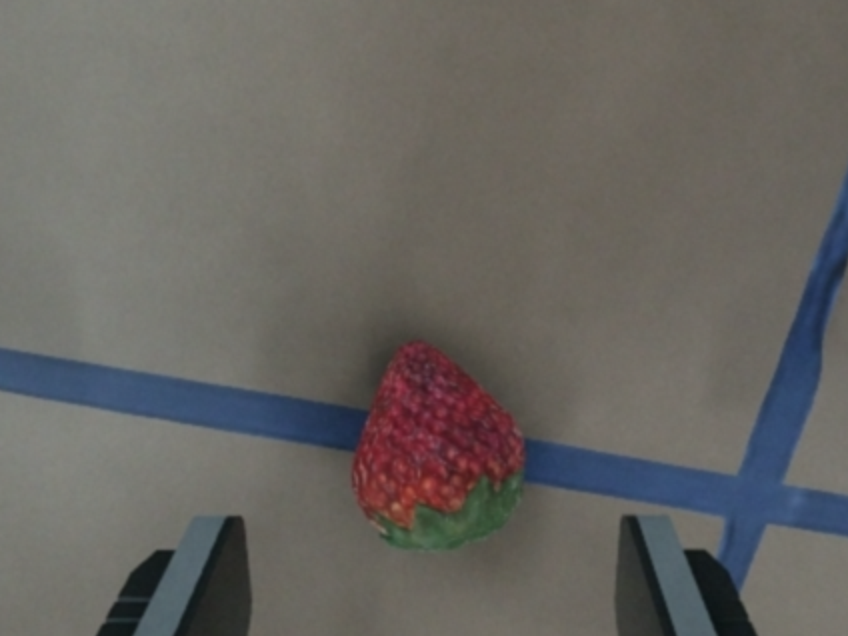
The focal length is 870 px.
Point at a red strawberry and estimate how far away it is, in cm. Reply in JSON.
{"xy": [421, 437], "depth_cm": 15.1}
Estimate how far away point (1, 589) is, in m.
0.194
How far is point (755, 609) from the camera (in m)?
0.196
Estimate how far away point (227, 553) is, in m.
0.127
